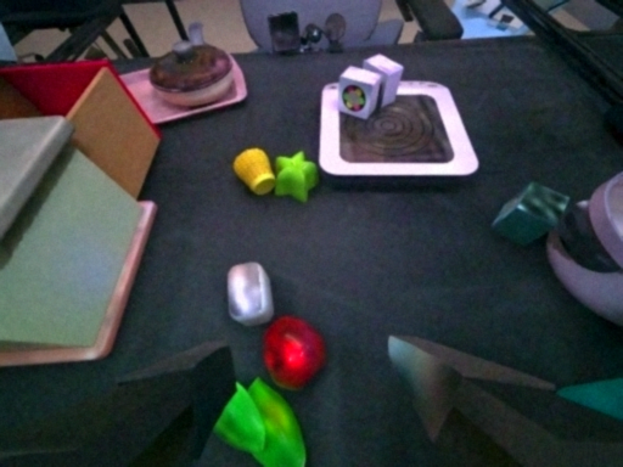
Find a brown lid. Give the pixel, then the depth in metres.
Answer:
(173, 66), 0.316 metres

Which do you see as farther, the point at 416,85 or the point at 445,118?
the point at 416,85

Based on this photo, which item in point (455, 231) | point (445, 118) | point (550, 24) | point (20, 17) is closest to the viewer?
point (455, 231)

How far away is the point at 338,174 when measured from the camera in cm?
22.4

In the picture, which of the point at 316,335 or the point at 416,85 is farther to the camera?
the point at 416,85

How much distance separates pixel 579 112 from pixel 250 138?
1.416ft

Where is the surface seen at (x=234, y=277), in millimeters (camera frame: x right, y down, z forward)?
(-57, 32, 170)

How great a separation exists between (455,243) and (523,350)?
0.307 feet

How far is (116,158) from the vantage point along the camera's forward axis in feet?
0.743

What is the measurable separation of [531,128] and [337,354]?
35.9 cm

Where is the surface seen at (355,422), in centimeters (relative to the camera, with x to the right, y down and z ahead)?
(3.0, 12.9, 15.9)

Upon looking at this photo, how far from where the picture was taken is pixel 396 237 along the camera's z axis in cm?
22.6

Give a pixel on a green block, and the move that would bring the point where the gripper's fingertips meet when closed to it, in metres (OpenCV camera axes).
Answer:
(523, 208), offset (0.174, -0.068, 0.099)

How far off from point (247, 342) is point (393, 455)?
0.124m

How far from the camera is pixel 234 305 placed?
0.161m

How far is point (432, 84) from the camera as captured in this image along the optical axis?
0.300 m

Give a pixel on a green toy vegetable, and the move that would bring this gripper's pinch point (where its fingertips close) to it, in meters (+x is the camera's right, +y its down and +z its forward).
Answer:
[287,431], offset (-0.017, 0.081, 0.058)

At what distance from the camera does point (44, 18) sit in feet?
1.560

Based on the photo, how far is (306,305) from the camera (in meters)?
0.199

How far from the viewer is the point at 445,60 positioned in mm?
380
